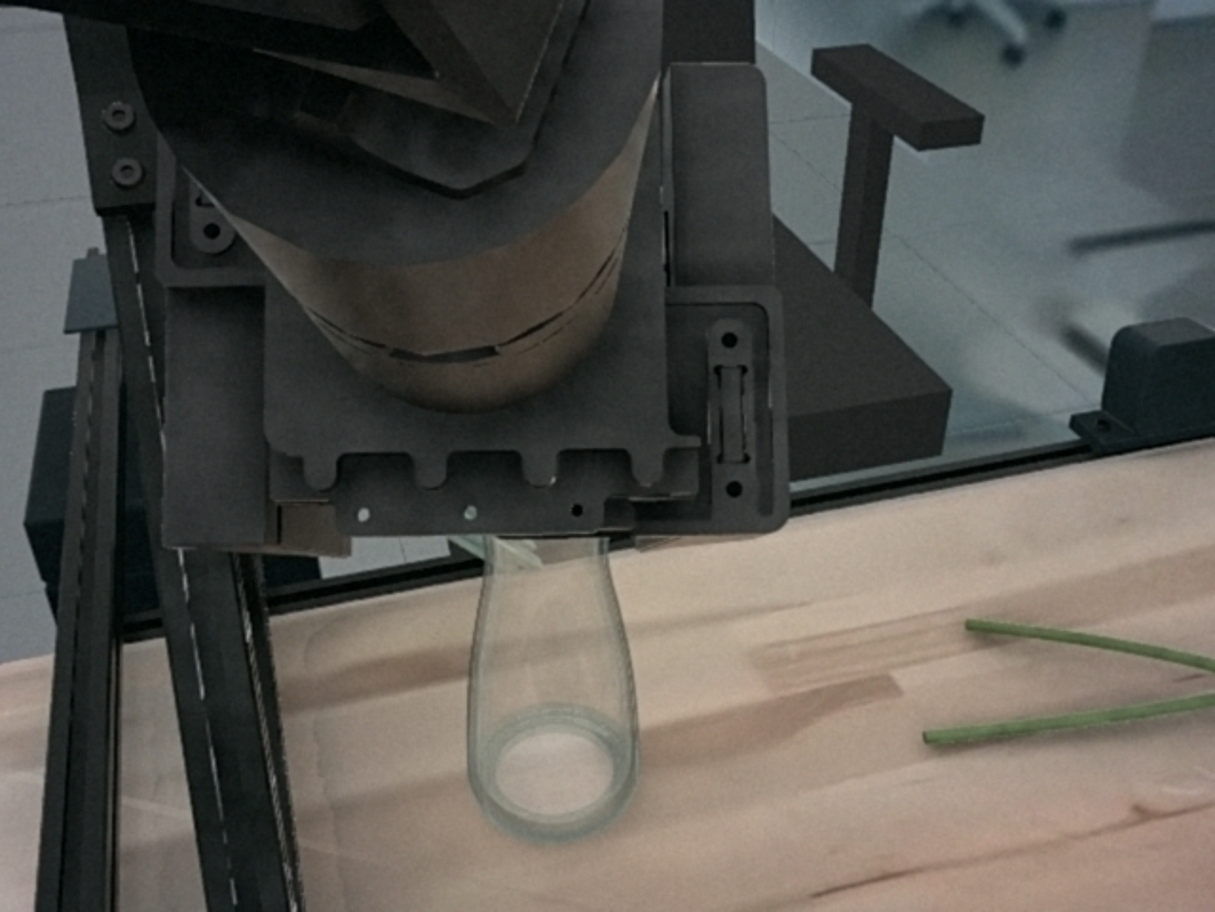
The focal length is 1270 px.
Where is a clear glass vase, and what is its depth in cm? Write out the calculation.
Location: (536, 719)
Edges: (467, 689), (635, 689)
Apparent size = 635 - 467 = 168 px
Real size ~ 5.3 cm
Distance = focal length * real size / apparent size = 1270 * 5.3 / 168 = 40.1 cm
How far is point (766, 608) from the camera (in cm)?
50.7
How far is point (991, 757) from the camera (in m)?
0.44
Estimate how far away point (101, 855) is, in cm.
38.3
